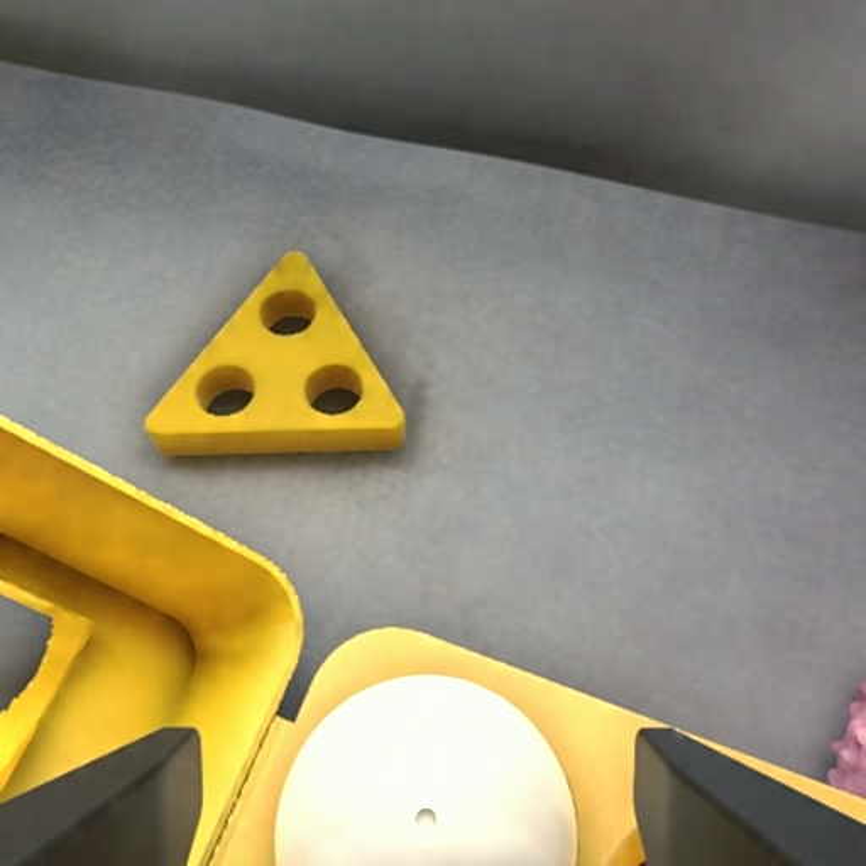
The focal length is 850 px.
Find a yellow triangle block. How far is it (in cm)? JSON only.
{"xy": [173, 423], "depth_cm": 16.9}
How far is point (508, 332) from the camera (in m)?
0.192
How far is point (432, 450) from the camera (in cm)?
17.8
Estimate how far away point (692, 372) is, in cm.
18.8
